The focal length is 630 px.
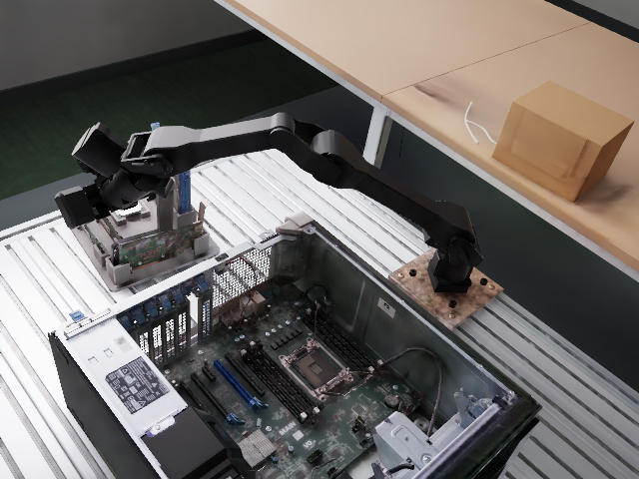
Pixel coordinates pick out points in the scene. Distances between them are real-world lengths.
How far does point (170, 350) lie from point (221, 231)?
1.009 feet

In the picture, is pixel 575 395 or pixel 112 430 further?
pixel 575 395

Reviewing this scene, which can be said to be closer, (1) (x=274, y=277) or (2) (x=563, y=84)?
(1) (x=274, y=277)

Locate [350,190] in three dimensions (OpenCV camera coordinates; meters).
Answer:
(0.067, -0.106, 1.347)

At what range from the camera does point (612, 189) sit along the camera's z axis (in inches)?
63.81

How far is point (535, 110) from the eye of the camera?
59.88 inches

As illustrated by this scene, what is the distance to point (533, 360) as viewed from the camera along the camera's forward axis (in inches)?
41.80

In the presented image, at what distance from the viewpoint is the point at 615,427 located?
3.226 feet

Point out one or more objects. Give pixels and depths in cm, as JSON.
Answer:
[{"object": "carton", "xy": [545, 153], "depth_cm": 153.9}, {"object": "gpu", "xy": [158, 250], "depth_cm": 107.4}]

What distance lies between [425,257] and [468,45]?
1.239m

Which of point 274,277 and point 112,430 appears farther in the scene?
point 274,277

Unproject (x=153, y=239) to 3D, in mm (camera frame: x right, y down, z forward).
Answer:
(-277, -1, 1047)

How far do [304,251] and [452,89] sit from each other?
3.643 ft

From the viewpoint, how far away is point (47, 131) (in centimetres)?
276.0

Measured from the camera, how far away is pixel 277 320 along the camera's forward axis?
1.020 metres

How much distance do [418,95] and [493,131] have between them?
0.819 ft

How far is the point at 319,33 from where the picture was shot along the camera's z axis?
82.09 inches

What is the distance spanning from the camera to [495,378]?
0.803 meters
